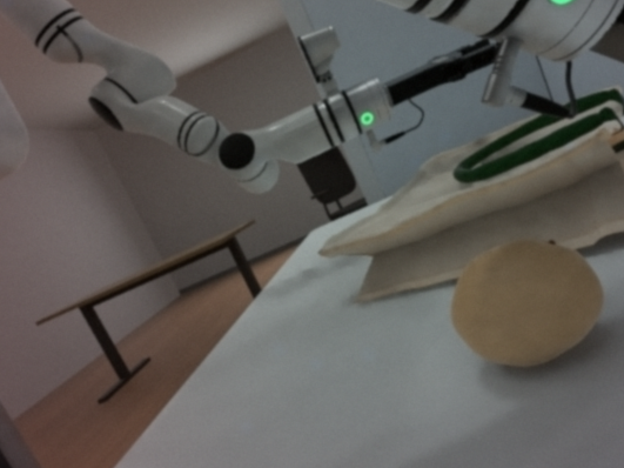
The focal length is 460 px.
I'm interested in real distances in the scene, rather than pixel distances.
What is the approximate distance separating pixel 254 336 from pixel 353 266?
0.15 metres

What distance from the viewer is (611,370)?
0.564ft

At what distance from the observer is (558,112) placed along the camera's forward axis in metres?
0.22

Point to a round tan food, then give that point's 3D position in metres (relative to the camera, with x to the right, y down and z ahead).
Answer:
(524, 299), at (0.083, 0.025, 0.176)

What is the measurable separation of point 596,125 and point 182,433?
34.8cm

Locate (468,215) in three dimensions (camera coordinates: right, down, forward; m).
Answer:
(0.125, -0.014, 0.363)

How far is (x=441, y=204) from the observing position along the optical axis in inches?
13.30

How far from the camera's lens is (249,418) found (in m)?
0.28

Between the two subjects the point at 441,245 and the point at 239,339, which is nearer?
the point at 441,245

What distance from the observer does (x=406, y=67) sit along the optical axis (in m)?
1.02

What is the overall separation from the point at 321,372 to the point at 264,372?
0.06 metres

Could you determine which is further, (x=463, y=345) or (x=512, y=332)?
(x=463, y=345)

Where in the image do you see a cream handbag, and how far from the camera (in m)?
(478, 173), 0.414 m

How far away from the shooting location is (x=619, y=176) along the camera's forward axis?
29.3cm

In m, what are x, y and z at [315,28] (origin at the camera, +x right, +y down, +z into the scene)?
(0.009, -0.445, 1.021)

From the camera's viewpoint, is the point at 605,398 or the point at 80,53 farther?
the point at 80,53

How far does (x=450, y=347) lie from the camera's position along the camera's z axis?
248mm

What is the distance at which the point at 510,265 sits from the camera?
184 mm
